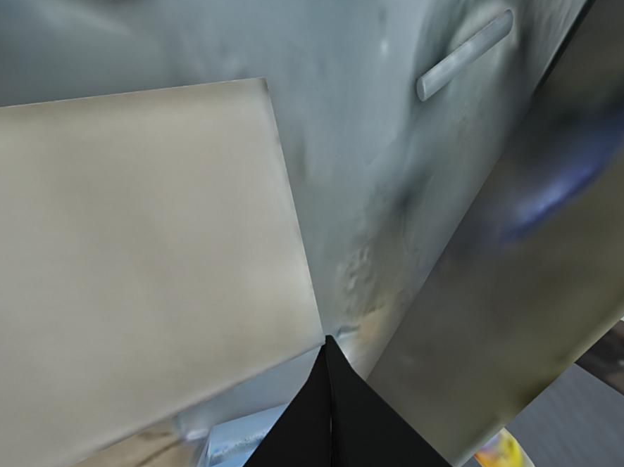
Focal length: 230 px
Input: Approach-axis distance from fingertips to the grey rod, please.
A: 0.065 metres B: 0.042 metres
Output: B
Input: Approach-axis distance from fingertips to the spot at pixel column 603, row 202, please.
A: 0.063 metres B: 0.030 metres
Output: B
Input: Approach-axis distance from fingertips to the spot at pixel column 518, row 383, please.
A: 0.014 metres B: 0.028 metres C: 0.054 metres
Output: A
